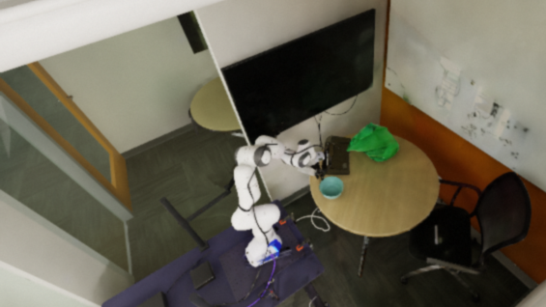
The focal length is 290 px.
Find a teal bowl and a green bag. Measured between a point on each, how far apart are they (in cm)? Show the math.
Teal bowl: pixel (335, 189), depth ≈ 203.9 cm
Green bag: pixel (379, 145), depth ≈ 210.9 cm
Difference across the image ≈ 45.2 cm
Depth difference = 210.9 - 203.9 = 7.0 cm
Straight-line distance = sqrt(difference across the image^2 + depth difference^2) = sqrt(45.2^2 + 7.0^2) = 45.7 cm
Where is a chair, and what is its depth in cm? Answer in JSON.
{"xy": [512, 212], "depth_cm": 160.3}
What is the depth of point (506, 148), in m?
1.72
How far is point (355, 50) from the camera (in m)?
2.07
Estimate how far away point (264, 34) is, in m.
1.74
